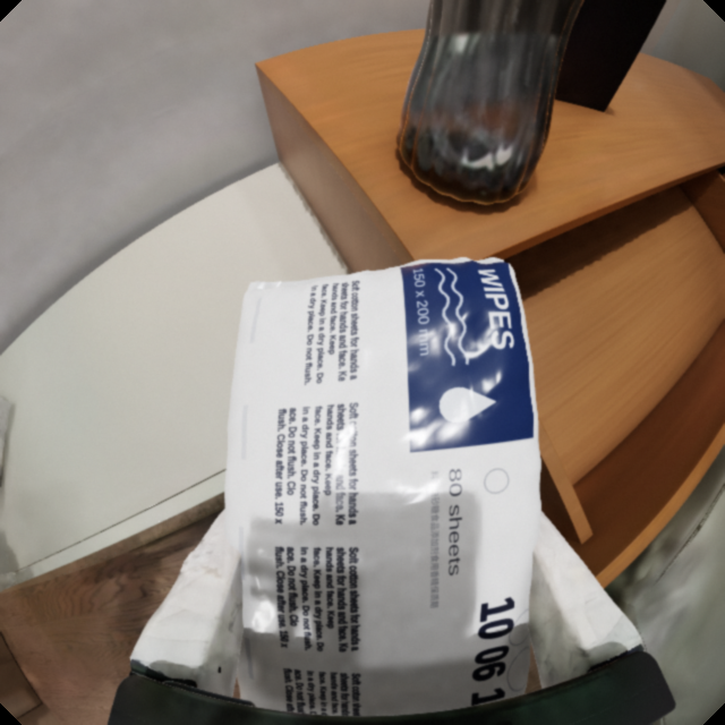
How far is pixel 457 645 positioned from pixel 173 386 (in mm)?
341

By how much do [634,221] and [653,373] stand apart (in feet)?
0.767

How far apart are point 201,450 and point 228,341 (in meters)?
0.114

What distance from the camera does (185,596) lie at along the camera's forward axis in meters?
0.064

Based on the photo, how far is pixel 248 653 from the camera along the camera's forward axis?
7.2 centimetres

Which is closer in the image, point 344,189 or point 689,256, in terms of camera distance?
point 344,189

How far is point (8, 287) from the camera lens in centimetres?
29.0

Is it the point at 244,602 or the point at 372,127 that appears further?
the point at 372,127

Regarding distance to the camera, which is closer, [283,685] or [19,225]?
[283,685]

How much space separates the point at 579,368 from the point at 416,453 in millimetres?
307

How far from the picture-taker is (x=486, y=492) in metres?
0.082

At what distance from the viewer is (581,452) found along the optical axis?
0.943 feet

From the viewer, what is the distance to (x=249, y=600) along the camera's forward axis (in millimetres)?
78

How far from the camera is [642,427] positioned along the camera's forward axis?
27.8cm

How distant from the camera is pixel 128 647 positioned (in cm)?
66.9

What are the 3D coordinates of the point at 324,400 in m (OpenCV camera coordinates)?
(-0.011, 0.011, 0.095)

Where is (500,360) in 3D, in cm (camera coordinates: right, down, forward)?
(4.0, 0.0, 9.3)
